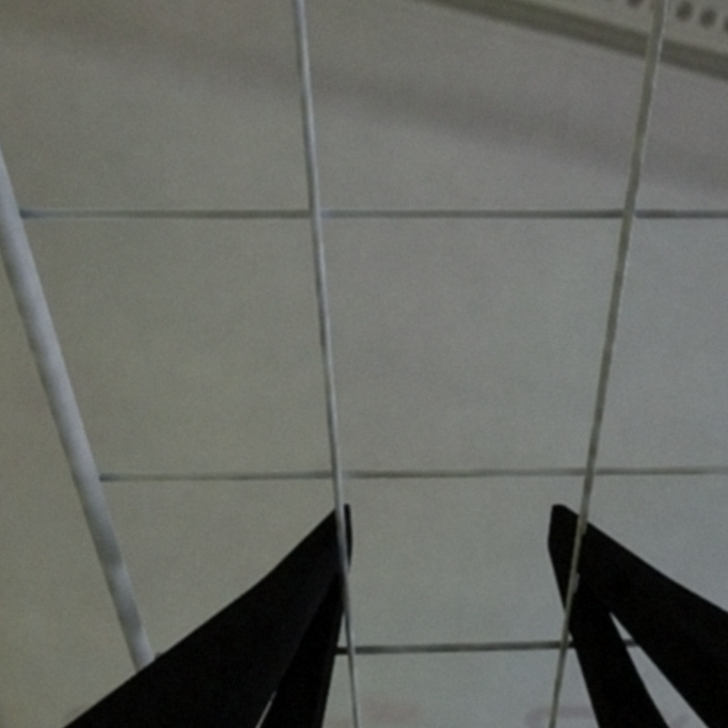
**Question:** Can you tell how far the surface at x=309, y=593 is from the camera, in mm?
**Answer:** 68 mm

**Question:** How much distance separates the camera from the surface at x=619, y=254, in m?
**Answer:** 0.049 m

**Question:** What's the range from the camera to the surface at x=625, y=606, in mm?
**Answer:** 56 mm

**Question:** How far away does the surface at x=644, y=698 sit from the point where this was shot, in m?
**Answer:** 0.062 m

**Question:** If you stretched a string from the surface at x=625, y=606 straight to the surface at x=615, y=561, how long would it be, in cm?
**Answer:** 0.7 cm

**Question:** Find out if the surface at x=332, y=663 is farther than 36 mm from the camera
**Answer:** yes

